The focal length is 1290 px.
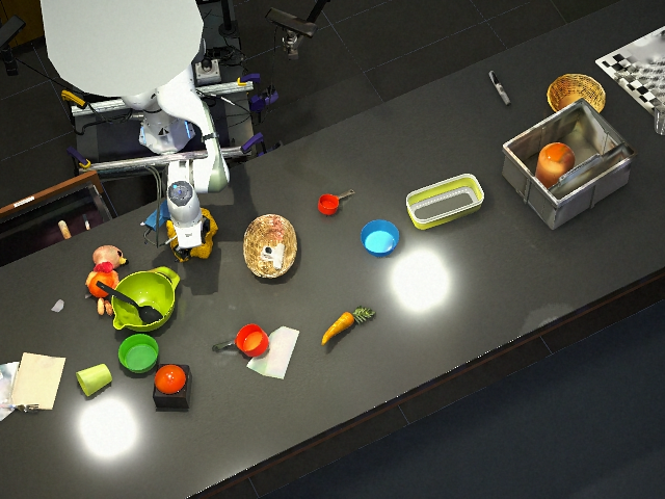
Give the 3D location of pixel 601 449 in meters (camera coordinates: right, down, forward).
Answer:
(0.956, 0.712, 4.603)

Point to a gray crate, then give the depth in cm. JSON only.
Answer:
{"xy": [612, 172], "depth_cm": 393.5}

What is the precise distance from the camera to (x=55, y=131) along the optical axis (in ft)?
17.81

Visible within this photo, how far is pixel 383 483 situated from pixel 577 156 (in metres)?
1.34

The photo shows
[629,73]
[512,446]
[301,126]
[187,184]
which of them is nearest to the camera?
[187,184]

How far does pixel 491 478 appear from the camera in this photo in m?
4.56

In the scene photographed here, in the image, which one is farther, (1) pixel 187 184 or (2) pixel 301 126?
(2) pixel 301 126

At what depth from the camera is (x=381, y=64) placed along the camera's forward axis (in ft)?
18.20

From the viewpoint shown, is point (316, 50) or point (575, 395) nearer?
point (575, 395)

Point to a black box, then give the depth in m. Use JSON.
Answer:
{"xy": [177, 391], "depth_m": 3.682}

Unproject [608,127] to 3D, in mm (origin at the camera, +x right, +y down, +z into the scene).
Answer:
(856, -379, 4015)

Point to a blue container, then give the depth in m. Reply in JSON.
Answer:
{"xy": [387, 234], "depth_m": 4.024}

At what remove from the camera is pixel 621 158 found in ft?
13.27

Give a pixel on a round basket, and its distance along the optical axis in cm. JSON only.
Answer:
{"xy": [565, 99], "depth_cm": 426.8}

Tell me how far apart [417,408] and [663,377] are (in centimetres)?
91.1

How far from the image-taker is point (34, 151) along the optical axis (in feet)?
17.65

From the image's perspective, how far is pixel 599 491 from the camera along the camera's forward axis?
178.10 inches

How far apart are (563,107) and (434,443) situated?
1.29 metres

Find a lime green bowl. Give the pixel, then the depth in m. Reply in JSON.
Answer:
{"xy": [144, 285], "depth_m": 3.927}

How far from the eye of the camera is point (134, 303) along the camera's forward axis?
3859 mm

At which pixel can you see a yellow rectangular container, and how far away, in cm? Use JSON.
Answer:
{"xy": [425, 207], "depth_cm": 407.3}

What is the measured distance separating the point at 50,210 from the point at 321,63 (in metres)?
1.71

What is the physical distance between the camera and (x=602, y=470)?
4563mm
